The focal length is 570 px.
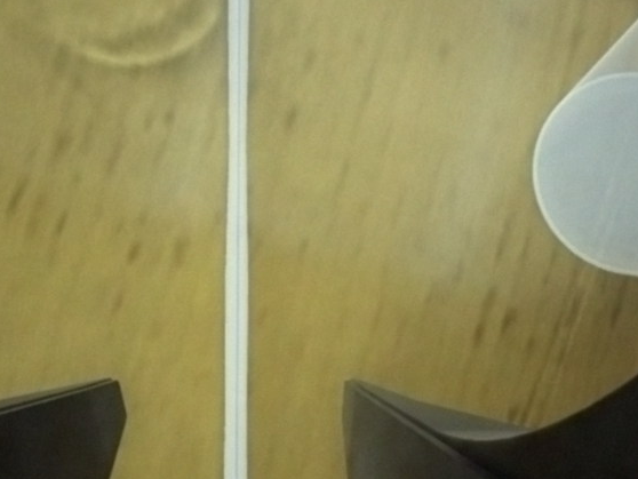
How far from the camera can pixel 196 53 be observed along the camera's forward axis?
0.170 m

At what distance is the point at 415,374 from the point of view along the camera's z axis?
0.164 m

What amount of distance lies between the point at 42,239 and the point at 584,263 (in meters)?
0.157

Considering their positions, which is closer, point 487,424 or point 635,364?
point 487,424

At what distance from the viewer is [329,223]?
0.548 feet

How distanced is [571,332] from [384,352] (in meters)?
0.054

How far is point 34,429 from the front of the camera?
0.077 metres

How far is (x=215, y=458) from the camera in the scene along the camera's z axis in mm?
159

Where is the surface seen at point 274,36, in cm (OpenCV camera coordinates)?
(-1.3, -6.0, 17.1)

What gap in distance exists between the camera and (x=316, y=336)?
0.538ft

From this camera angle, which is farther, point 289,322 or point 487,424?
point 289,322

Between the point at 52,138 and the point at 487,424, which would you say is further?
the point at 52,138

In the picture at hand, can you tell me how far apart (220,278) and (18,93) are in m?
0.081

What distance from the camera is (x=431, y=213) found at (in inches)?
6.65

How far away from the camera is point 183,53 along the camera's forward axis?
0.556ft

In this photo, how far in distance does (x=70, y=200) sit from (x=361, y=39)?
0.321 ft

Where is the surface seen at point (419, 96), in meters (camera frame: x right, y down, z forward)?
(0.029, -0.042, 0.172)

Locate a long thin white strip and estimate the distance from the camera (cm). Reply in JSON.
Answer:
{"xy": [238, 224], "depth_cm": 15.9}
